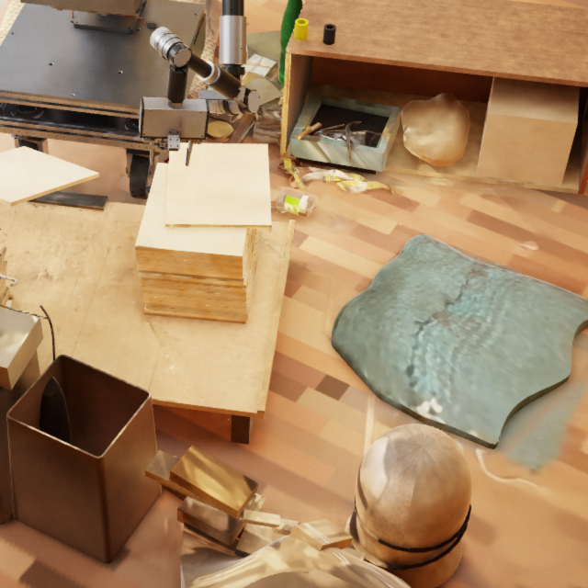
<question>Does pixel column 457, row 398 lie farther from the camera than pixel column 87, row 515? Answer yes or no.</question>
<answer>yes</answer>
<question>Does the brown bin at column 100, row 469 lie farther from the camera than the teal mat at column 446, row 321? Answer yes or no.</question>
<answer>no</answer>
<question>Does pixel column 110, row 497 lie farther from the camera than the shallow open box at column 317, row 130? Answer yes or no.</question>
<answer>no</answer>
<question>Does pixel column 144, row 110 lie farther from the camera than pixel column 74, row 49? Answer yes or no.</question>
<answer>no</answer>
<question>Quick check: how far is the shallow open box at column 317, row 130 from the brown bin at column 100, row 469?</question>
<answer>That's roughly 1.5m.</answer>
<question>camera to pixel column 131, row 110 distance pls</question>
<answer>It's about 3.1m away.</answer>
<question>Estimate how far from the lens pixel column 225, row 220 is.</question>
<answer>Maybe 2.8m.</answer>
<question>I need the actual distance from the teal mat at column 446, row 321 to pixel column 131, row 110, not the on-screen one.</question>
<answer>Close to 1.0m.</answer>
